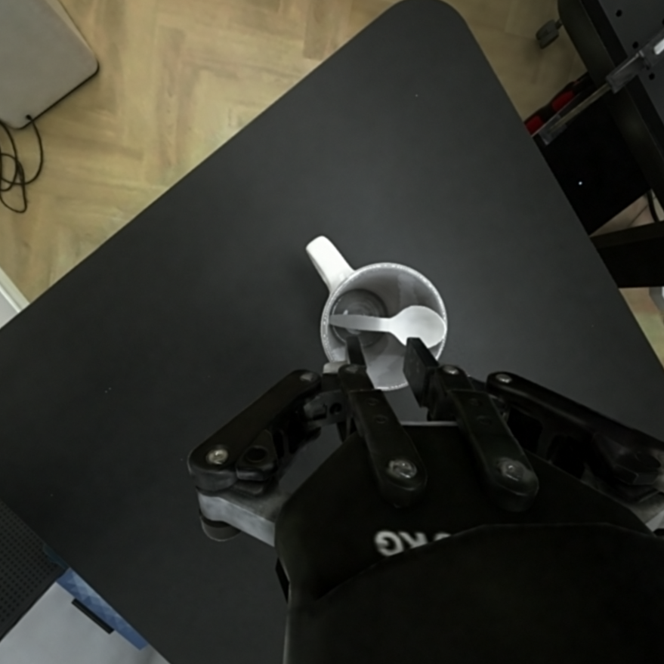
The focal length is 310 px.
Does point 617,38 fall at a range of less than 5 inches from the camera?
[A] Yes [B] No
=> [B] No
Which has the larger distance to the camera, the white plastic spoon located at 427,329 or point 262,551?
[A] point 262,551 [B] the white plastic spoon located at 427,329
=> [A] point 262,551
is the camera less than 2.2 inches away from point 529,607
[A] Yes [B] No
=> [A] Yes
